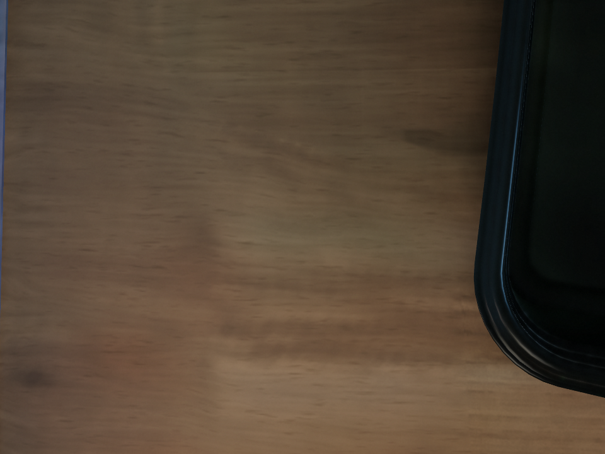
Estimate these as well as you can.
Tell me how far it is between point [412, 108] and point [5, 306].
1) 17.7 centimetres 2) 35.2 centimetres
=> 1)
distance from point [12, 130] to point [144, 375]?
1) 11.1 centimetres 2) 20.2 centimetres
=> 1)
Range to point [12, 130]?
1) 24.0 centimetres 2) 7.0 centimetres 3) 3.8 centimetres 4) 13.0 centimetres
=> 1)
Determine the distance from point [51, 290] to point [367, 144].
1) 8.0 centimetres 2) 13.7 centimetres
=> 2)
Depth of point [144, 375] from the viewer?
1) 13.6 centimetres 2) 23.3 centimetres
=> 2)
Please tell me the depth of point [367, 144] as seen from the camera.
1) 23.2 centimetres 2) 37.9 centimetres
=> 1)
